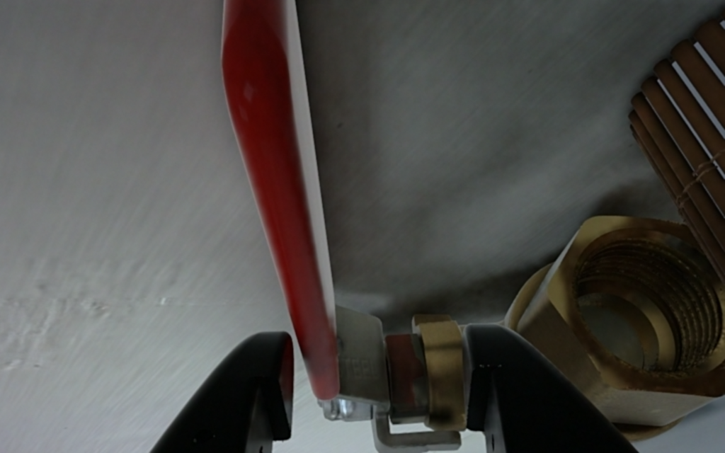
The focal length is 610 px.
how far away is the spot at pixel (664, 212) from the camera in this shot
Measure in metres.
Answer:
0.097
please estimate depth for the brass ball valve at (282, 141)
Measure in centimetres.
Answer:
3.5
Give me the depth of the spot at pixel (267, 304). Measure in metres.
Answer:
0.090
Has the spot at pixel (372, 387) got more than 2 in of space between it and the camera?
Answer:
yep
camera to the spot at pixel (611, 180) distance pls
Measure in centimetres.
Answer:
8.3
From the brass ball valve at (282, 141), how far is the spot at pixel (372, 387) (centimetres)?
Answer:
6.0
